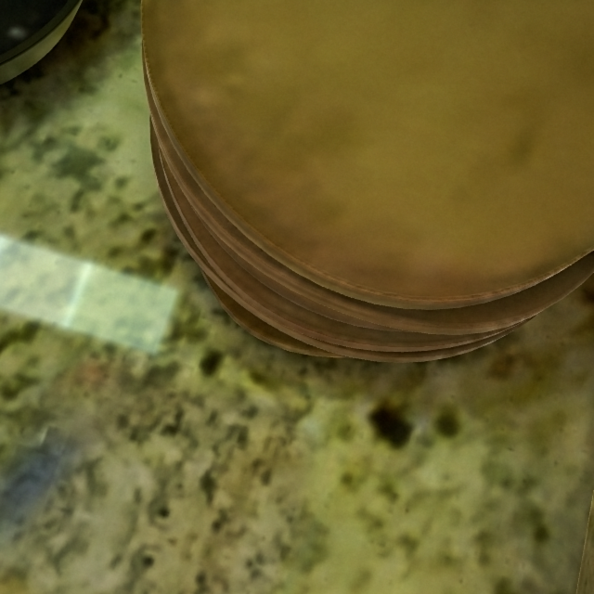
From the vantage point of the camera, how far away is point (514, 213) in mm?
213

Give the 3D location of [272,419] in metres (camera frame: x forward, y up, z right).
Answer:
(0.268, -0.047, -0.009)

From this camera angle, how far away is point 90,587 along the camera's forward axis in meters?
0.245

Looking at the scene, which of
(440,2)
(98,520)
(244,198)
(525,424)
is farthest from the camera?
(525,424)

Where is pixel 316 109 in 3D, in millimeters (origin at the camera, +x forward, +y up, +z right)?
(214, 57, 6)

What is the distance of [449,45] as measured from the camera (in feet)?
0.740

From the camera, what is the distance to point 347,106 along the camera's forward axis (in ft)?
0.706

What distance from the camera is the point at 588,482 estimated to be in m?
0.278

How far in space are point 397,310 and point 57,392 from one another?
0.435ft

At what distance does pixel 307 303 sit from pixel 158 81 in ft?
0.270

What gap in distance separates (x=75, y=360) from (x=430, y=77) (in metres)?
0.162

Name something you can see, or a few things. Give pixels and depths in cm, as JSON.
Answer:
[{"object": "round brown mat", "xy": [239, 284], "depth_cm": 23.3}]

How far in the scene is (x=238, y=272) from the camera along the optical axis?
233 mm

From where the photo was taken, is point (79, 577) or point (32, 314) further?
point (32, 314)

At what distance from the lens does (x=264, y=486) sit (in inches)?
10.30

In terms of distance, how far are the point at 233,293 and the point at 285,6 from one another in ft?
0.315

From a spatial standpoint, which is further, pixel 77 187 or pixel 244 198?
pixel 77 187

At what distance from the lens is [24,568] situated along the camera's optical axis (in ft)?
0.802
